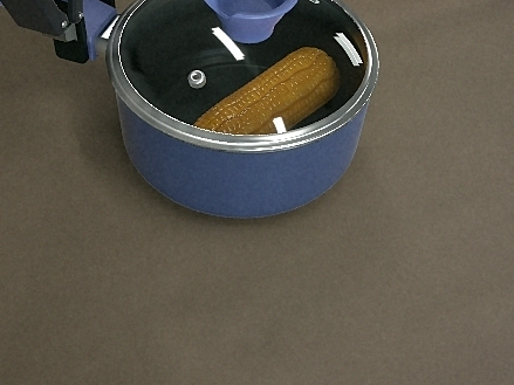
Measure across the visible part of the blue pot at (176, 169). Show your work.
Real span ≈ 14.3 cm
Opposite edges: (127, 152), (351, 160)
Span in the image = √((351 − 127)² + (160 − 152)²) = 224 px
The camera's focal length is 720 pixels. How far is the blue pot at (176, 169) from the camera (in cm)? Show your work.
Depth = focal length × real span / span in the image = 720 × 14.3 / 224 = 46.0 cm
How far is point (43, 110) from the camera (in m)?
0.514
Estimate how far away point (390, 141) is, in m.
0.536
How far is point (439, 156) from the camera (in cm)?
53.1
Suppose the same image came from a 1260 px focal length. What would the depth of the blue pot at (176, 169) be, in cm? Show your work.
Depth = focal length × real span / span in the image = 1260 × 14.3 / 224 = 80.4 cm
